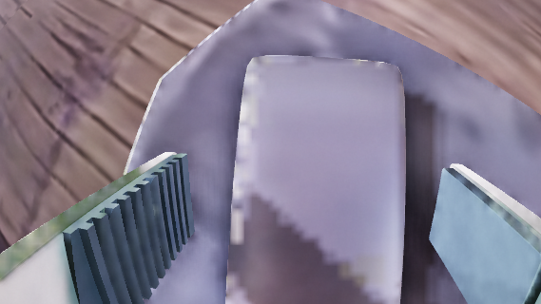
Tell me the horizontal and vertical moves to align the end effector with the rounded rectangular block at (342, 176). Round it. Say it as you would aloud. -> one centimetre right, zero centimetres up
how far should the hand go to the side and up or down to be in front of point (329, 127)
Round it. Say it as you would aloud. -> zero centimetres right, two centimetres up
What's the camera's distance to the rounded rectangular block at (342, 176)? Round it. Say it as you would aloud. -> nine centimetres
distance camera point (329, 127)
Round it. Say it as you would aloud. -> nine centimetres
